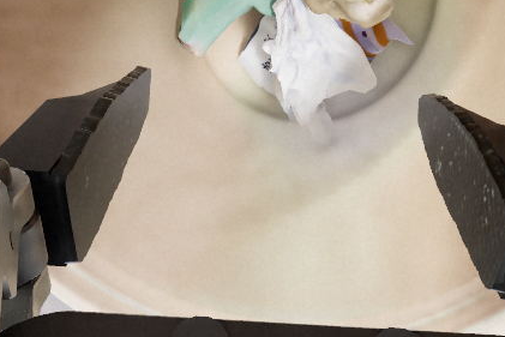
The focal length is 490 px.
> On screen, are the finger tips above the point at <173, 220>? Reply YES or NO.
YES
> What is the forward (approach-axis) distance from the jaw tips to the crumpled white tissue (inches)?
8.0 inches
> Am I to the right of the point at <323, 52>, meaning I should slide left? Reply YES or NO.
NO
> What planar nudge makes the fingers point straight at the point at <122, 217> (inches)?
Left 3.0 inches, down 3.8 inches
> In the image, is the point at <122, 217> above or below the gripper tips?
Below
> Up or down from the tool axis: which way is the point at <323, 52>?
Down
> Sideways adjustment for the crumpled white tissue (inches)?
Right 1.1 inches
